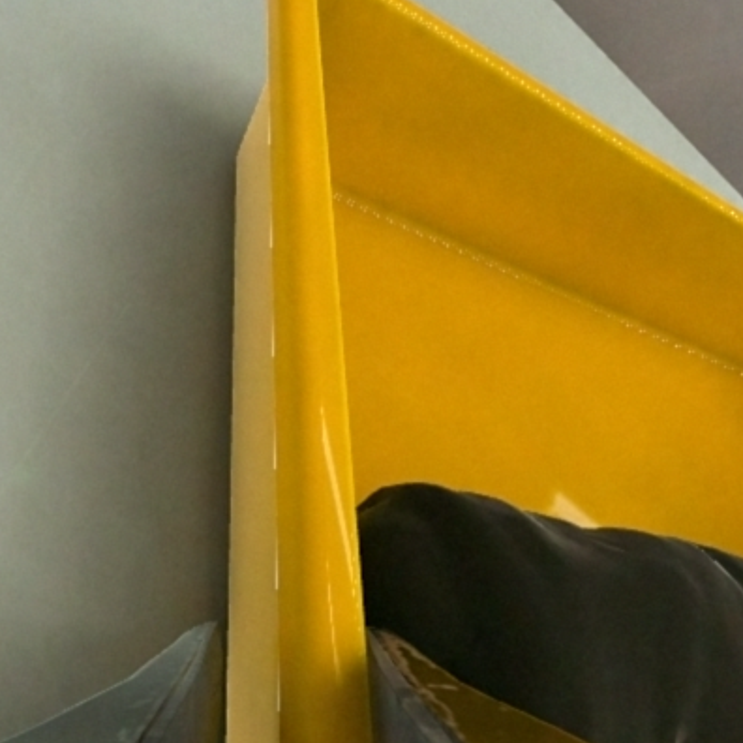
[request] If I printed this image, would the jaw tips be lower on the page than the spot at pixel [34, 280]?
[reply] yep
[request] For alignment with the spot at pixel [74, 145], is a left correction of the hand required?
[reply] yep
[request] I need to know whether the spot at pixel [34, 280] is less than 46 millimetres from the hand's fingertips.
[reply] nope
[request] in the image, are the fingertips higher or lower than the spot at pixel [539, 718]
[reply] higher
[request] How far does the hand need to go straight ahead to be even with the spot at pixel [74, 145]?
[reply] roughly 136 millimetres
